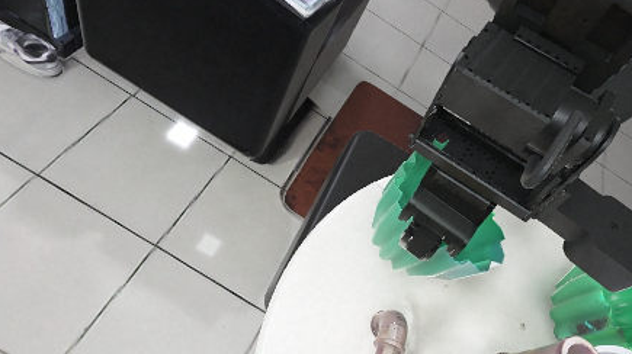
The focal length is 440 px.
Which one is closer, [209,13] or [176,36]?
[209,13]

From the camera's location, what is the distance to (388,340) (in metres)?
0.447

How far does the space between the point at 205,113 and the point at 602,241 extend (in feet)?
4.508

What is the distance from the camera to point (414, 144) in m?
0.310

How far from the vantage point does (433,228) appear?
33.0 centimetres

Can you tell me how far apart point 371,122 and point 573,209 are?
1642mm

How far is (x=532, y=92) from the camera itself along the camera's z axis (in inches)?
9.16

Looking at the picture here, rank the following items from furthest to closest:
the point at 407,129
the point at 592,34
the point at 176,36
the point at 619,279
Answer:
the point at 407,129, the point at 176,36, the point at 619,279, the point at 592,34

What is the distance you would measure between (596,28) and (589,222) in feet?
0.403

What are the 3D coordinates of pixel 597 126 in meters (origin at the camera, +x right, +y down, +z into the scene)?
(0.152, -0.027, 0.224)

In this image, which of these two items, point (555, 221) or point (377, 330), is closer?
point (555, 221)

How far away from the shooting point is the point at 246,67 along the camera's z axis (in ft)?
4.054

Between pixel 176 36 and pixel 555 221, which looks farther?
pixel 176 36

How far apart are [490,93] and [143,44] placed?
1.348 metres

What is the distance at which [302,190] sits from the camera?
162.6cm

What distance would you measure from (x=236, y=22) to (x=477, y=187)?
97.3 centimetres

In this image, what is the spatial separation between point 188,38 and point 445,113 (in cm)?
109.7

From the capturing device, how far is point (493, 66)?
0.239m

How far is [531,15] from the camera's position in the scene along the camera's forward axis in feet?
0.792

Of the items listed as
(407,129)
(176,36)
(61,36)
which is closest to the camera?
(176,36)

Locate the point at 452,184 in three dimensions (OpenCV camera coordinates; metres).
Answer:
(0.099, 0.005, 0.310)

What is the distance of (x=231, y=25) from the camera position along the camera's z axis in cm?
114.5

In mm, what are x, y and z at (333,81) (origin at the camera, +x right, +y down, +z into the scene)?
(83, -426, 1955)
